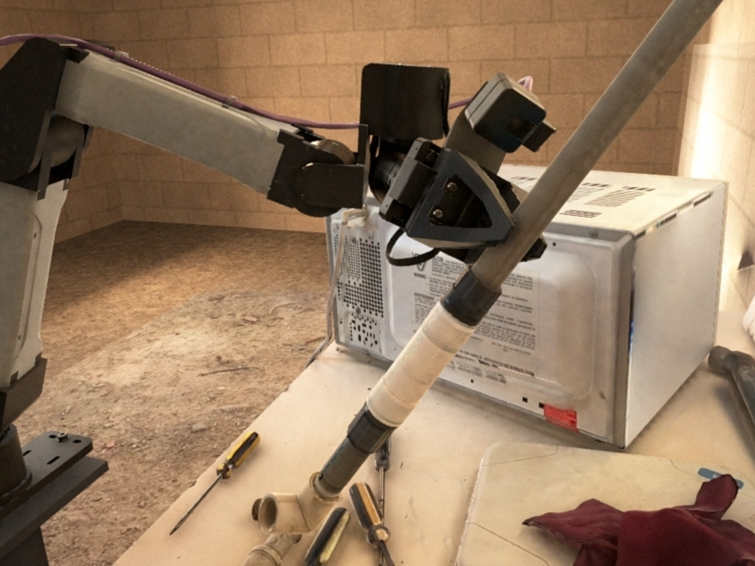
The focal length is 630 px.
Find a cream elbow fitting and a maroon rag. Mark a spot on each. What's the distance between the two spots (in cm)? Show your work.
Cream elbow fitting: pixel (284, 512), depth: about 44.6 cm
Maroon rag: pixel (710, 561), depth: about 46.0 cm
Difference across the image: about 31.3 cm
Depth difference = 46.0 - 44.6 = 1.4 cm
Straight-line distance = sqrt(difference across the image^2 + depth difference^2) = sqrt(31.3^2 + 1.4^2) = 31.3 cm
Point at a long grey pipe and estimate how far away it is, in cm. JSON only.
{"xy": [415, 379], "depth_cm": 41.3}
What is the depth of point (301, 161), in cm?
50.6
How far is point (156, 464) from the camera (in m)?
1.92
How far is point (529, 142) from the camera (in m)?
0.46
